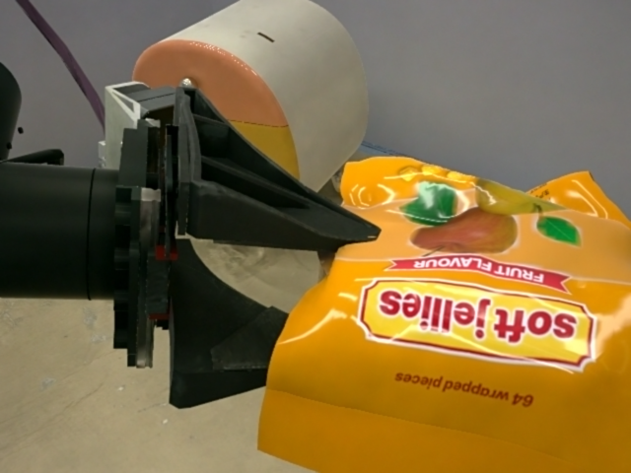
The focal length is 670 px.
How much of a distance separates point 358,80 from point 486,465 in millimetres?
623

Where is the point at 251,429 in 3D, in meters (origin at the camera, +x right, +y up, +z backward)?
(-0.057, -0.173, -0.597)

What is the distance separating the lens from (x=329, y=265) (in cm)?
25.6

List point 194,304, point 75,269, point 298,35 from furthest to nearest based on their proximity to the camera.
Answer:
point 298,35
point 194,304
point 75,269

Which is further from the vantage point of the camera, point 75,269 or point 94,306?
point 94,306

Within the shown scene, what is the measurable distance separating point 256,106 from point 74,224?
1.423 feet

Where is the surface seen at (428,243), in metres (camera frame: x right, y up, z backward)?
(0.042, -0.003, -0.249)

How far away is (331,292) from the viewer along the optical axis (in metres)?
0.233

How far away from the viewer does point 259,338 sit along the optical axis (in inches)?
11.52

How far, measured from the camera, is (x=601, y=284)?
220 mm

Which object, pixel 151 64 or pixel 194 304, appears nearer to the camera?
pixel 194 304

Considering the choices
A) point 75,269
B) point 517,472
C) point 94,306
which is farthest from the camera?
point 94,306

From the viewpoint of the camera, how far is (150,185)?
0.924ft

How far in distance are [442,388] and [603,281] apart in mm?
65

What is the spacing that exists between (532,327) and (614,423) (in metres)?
0.036

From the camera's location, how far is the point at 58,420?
2.101ft

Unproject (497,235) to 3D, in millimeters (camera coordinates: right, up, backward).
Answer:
(66, 1, -243)

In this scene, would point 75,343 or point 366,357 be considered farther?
point 75,343

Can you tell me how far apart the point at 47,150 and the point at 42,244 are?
0.205 ft

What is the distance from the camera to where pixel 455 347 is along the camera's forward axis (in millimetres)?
212

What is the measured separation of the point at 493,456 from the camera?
8.31 inches

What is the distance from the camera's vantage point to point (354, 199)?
295mm

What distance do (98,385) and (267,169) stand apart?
47.1 centimetres
